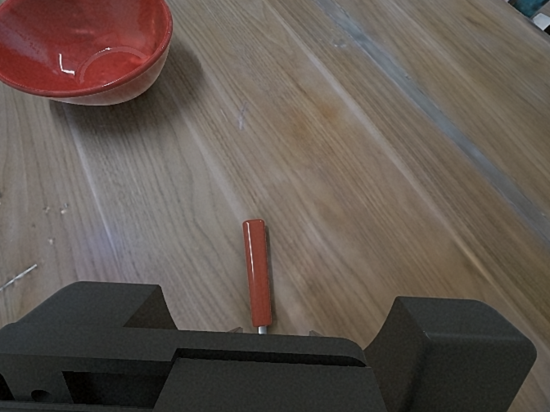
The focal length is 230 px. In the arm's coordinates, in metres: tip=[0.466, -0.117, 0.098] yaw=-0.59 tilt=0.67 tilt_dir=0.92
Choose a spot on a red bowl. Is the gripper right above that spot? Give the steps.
Red bowl: at (55, 20)
Spot straight below the gripper: (273, 321)
Offset right in the image ≈ -0.249 m
Offset up in the image ≈ 0.281 m
Image right, in the arm's axes = (cos(yaw), sin(yaw)) = (cos(-0.59), sin(-0.59)) = (0.831, -0.556)
Image up, in the arm's axes = (-sin(yaw), cos(yaw)) = (0.556, 0.831)
Move = offset right × image right + offset up × image up = -0.249 × (0.831, -0.556) + 0.281 × (0.556, 0.831) = (-0.051, 0.372) m
Goal = tip + move = (0.466, -0.117) + (-0.051, 0.372) = (0.415, 0.255) m
Distance to move = √((-0.051)² + 0.372²) = 0.375 m
Lined up (within 0.02 m)? 0.375 ≥ 0.02, so no
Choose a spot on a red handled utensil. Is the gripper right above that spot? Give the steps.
Red handled utensil: at (260, 266)
Spot straight below the gripper: (273, 321)
Offset right in the image ≈ -0.013 m
Offset up in the image ≈ 0.042 m
Image right, in the arm's axes = (cos(yaw), sin(yaw)) = (cos(-0.59), sin(-0.59)) = (0.831, -0.556)
Image up, in the arm's axes = (-sin(yaw), cos(yaw)) = (0.556, 0.831)
Move = offset right × image right + offset up × image up = -0.013 × (0.831, -0.556) + 0.042 × (0.556, 0.831) = (0.013, 0.042) m
Goal = tip + move = (0.466, -0.117) + (0.013, 0.042) = (0.479, -0.075) m
Distance to move = √(0.013² + 0.042²) = 0.044 m
Lined up (within 0.02 m)? 0.044 ≥ 0.02, so no
